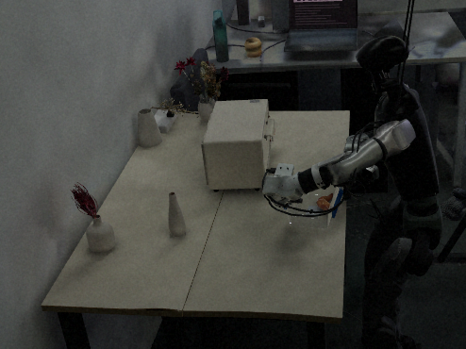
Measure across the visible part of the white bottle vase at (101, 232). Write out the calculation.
Physical size ≈ 7.4 cm
Edge pixels: (86, 236), (113, 230)
Size in pixels = √((113 − 86)² + (236 − 230)²) = 28 px
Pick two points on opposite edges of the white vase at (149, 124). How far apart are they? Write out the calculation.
Physical size ≈ 13.7 cm
Edge pixels: (149, 108), (149, 146)
Size in pixels = 146 − 108 = 38 px
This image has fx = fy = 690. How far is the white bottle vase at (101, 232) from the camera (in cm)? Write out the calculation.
Depth = focal length × physical size / size in pixels = 690 × 7.4 / 28 = 182.4 cm
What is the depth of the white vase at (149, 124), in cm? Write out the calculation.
Depth = focal length × physical size / size in pixels = 690 × 13.7 / 38 = 248.8 cm
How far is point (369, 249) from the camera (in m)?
2.324
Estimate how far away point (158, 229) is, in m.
2.006
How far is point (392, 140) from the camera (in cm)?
177.8
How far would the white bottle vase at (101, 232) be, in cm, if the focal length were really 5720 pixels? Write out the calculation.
Depth = focal length × physical size / size in pixels = 5720 × 7.4 / 28 = 1511.7 cm
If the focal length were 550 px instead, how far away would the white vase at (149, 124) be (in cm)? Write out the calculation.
Depth = focal length × physical size / size in pixels = 550 × 13.7 / 38 = 198.3 cm
